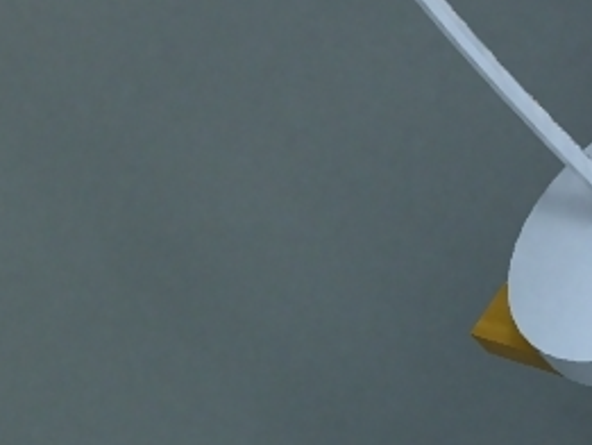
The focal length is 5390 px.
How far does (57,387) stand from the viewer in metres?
3.428

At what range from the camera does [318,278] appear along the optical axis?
11.525ft

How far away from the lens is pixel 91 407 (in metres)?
3.447

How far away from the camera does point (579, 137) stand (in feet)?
11.790

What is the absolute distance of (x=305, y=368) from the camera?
3529mm

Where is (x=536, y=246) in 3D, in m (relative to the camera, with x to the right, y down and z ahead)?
(0.127, 0.013, 2.863)

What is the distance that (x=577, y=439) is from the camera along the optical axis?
3669 mm

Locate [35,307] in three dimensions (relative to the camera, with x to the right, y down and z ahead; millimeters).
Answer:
(-164, 54, 3401)

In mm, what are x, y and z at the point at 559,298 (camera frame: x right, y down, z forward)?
(138, 40, 2824)

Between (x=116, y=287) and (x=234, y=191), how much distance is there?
0.328ft

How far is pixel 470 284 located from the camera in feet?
11.750

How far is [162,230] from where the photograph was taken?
343.6cm

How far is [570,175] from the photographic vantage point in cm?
288.3
